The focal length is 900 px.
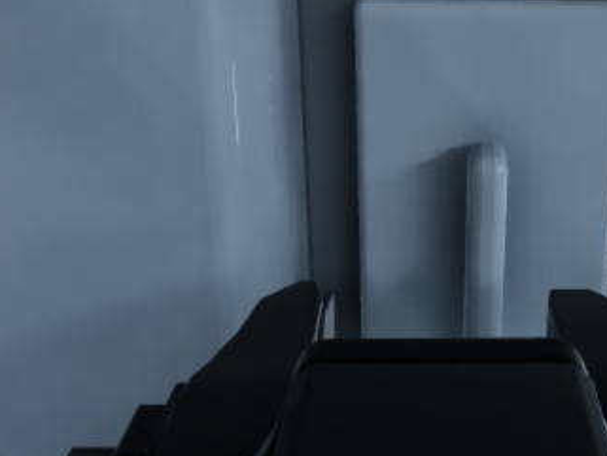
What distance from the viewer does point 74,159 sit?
0.166 m

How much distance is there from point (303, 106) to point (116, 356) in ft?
0.197

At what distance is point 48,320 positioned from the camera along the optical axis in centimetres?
18.2

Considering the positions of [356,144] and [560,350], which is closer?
[560,350]

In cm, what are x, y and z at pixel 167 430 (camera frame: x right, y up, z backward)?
(-1.6, -2.4, -11.6)

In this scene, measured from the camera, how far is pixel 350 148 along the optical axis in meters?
0.173

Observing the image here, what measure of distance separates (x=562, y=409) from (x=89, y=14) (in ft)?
0.354

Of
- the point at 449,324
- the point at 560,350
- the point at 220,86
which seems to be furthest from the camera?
the point at 449,324

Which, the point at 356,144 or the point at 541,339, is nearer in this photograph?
the point at 541,339

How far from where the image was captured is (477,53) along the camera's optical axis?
6.15 inches

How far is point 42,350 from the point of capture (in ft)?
0.606

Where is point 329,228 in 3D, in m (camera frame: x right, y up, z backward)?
(0.005, 0.000, -0.181)

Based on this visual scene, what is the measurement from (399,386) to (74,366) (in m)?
0.116

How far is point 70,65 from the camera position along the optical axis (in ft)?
0.517

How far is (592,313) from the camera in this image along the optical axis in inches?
5.51

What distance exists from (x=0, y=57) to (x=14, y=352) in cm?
5.9

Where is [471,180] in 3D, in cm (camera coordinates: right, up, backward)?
(3.0, 0.8, -15.6)

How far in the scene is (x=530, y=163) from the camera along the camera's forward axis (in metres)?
0.164

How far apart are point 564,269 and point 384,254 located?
0.035m

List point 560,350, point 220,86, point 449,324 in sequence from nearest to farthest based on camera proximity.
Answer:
point 560,350 → point 220,86 → point 449,324

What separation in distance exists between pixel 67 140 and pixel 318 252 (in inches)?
2.06

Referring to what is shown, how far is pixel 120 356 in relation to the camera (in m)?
0.183

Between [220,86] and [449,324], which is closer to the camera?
[220,86]
